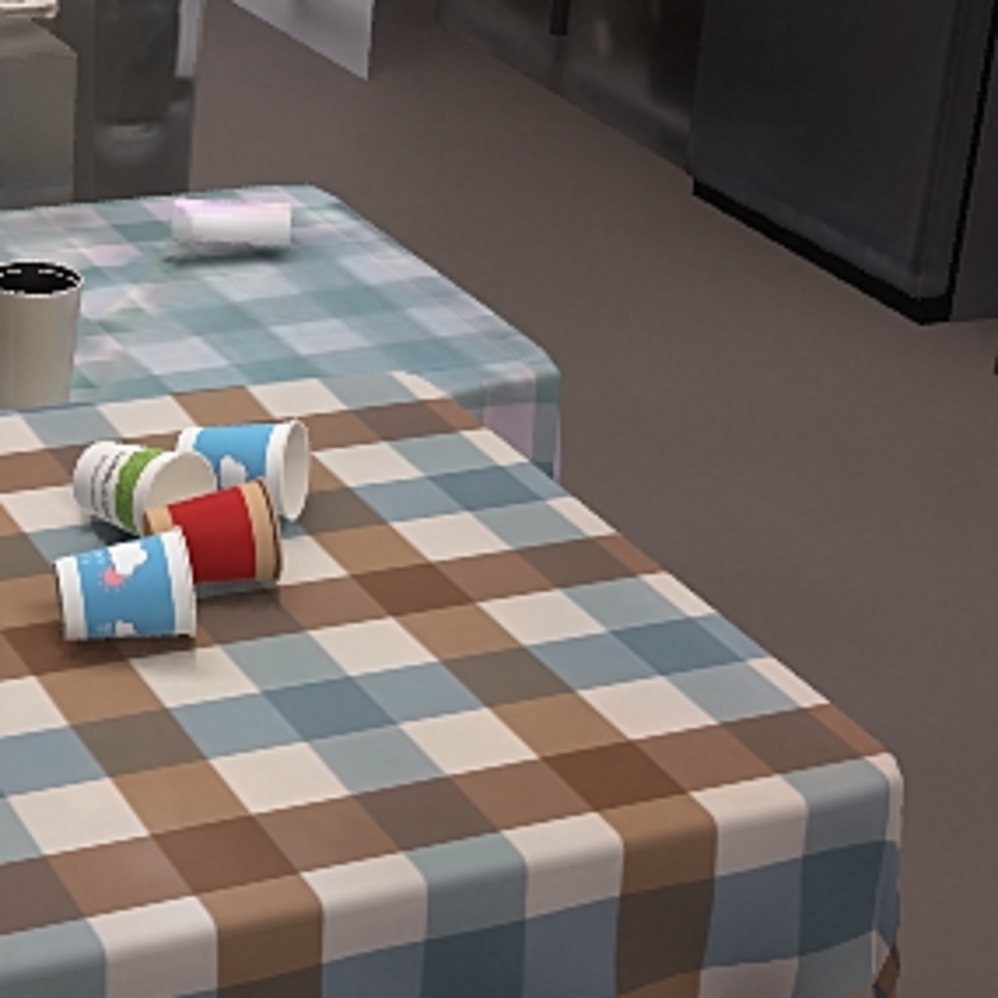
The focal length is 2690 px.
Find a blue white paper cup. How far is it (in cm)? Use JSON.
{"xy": [124, 597], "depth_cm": 169.4}
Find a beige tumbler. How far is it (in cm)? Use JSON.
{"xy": [22, 369], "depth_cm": 218.3}
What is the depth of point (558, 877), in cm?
152.7
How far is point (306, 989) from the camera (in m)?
1.475
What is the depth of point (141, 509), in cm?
181.7
